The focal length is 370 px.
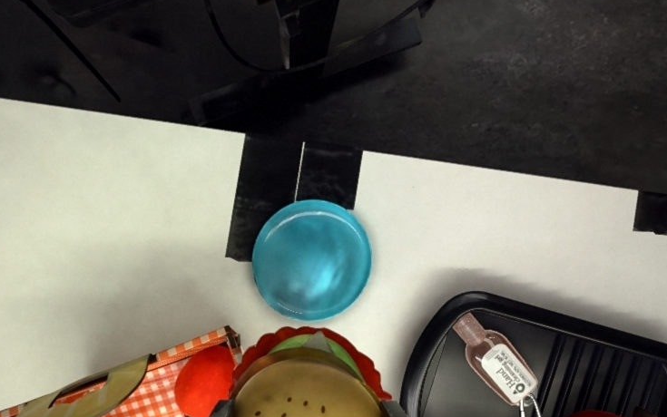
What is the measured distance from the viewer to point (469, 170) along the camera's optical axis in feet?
1.088

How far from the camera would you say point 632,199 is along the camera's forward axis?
0.348m

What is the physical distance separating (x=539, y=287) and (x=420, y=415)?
0.491ft

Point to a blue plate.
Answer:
[323, 274]

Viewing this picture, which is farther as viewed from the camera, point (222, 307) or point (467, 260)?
point (467, 260)

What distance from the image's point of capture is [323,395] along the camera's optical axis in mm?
137

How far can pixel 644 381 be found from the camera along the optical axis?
13.62 inches

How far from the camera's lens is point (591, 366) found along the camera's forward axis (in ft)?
1.113

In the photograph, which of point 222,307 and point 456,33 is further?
point 456,33

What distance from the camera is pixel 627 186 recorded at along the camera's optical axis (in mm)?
1187

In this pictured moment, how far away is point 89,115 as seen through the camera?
295 millimetres

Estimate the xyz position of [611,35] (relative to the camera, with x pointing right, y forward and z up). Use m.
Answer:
(0.789, 1.180, 0.494)

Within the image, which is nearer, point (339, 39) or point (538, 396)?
point (538, 396)

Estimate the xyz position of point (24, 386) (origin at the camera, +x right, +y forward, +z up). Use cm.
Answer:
(-26.6, 28.7, -15.3)

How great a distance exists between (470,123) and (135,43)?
98.9 cm

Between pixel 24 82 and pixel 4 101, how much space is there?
966mm

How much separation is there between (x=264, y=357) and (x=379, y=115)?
1.012 meters

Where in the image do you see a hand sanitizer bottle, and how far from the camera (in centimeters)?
(486, 350), 31.0 centimeters

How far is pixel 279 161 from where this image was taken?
0.313 metres
